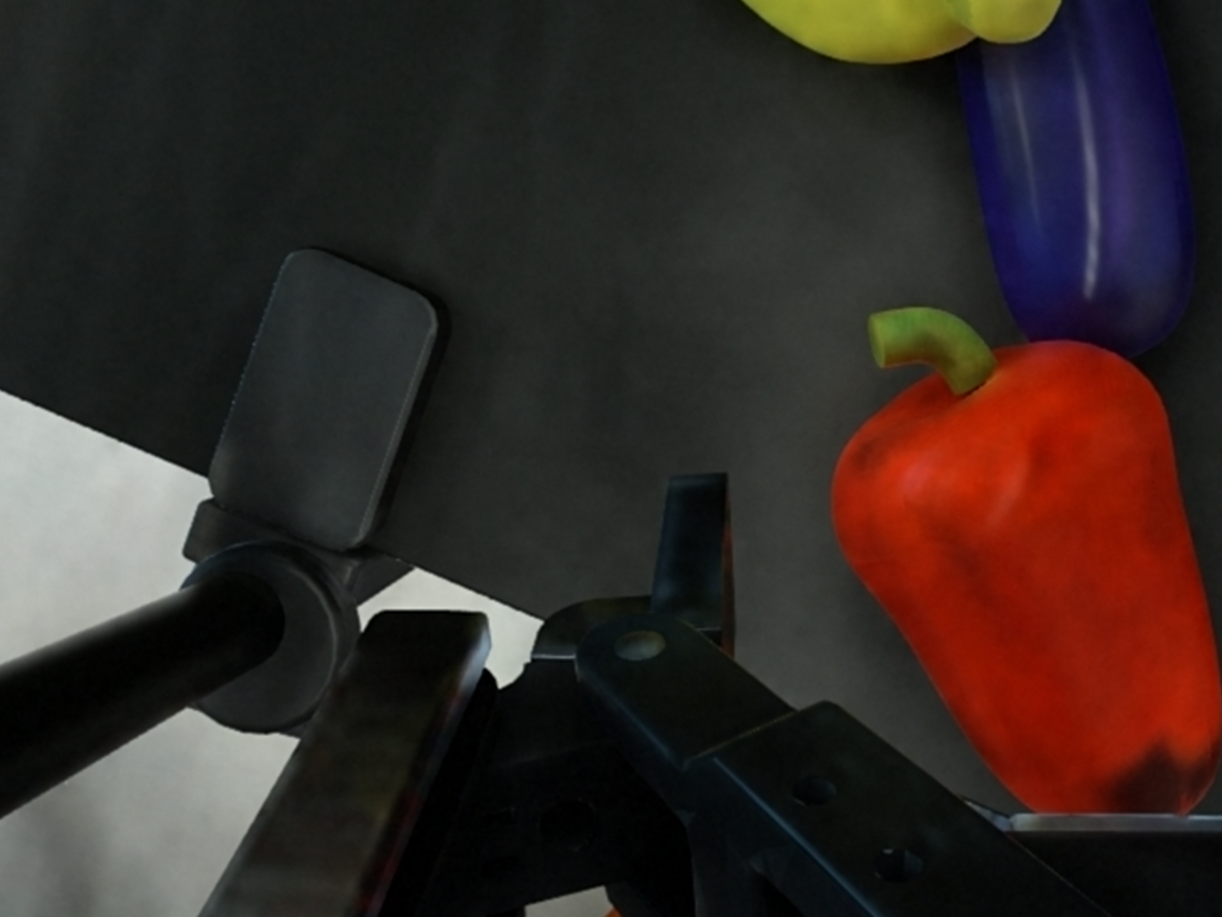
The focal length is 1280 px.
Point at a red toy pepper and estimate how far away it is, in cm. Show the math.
Location: (1082, 711)
Opposite edges: (875, 597), (1188, 530)
Apparent size = √((1188 - 875)² + (597 - 530)²) = 320 px
Actual size ≈ 4.3 cm
Distance from the camera = focal length · actual size / apparent size = 1280 · 4.3 / 320 = 17.2 cm
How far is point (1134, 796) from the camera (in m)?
0.17
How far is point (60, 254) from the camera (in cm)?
22.4
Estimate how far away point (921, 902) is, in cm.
7.7
